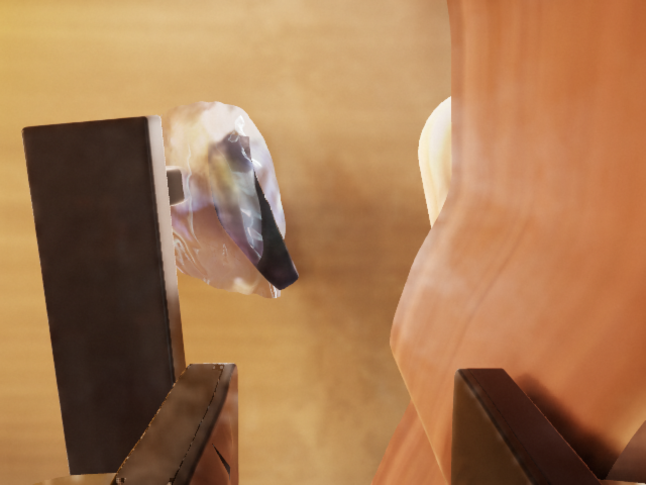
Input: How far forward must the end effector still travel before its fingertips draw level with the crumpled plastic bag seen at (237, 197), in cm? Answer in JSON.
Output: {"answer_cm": 32.0}
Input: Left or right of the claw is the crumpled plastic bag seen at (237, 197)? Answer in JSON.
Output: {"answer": "left"}
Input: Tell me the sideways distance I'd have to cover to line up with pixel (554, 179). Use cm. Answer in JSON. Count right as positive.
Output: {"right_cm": 3.5}
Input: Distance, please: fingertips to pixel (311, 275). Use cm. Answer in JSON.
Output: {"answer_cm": 38.3}
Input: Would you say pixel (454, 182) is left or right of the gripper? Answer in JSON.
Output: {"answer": "right"}
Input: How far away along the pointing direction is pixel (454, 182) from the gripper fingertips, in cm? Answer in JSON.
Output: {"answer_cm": 7.0}
